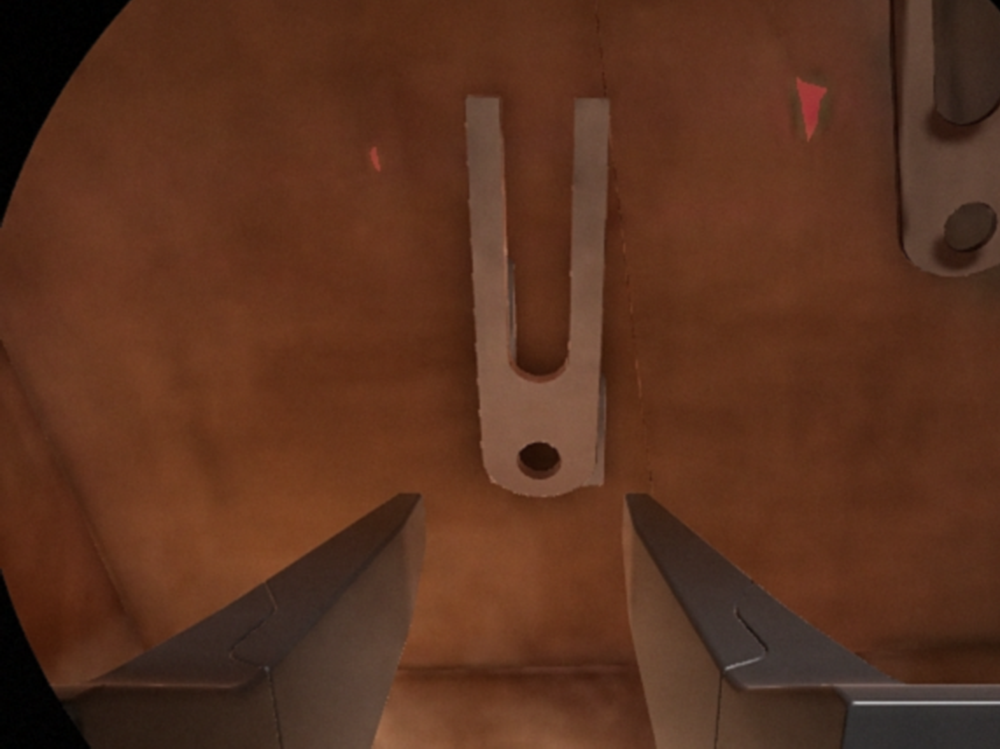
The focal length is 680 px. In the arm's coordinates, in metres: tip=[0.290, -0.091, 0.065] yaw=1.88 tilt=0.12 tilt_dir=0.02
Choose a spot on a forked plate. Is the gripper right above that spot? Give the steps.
Forked plate: at (528, 401)
Where the gripper would land: (536, 425)
Offset right in the image: about -0.001 m
Offset up in the image: about 0.006 m
Image right, in the arm's axes = (cos(yaw), sin(yaw)) = (cos(1.88), sin(1.88)) = (-0.304, 0.953)
Image up, in the arm's axes = (-sin(yaw), cos(yaw)) = (-0.953, -0.304)
Move = offset right * image right + offset up * image up = -0.001 * (-0.304, 0.953) + 0.006 * (-0.953, -0.304) = (-0.005, -0.003) m
Goal = tip + move = (0.290, -0.091) + (-0.005, -0.003) = (0.285, -0.094) m
Length of the move = sqrt((-0.005)^2 + (-0.003)^2) = 0.006 m
Lined up (within 0.02 m)? 0.006 < 0.02, so yes
